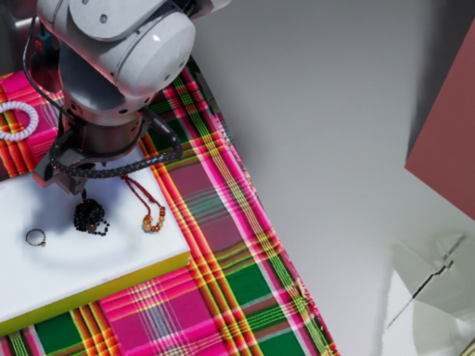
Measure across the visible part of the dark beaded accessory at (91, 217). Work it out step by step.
Actual span: about 3.5 cm
Edges: (88, 233), (96, 200)
Span in pixels = sqrt((96 - 88)^2 + (233 - 200)^2) = 34 px
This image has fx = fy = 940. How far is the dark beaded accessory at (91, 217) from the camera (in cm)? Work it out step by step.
Distance from the camera = focal length * actual span / span in pixels = 940 * 3.5 / 34 = 96.8 cm
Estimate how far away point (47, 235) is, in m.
0.960
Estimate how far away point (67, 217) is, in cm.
97.3
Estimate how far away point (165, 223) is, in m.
0.981
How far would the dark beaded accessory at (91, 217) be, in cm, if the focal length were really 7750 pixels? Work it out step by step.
Distance from the camera = focal length * actual span / span in pixels = 7750 * 3.5 / 34 = 797.8 cm
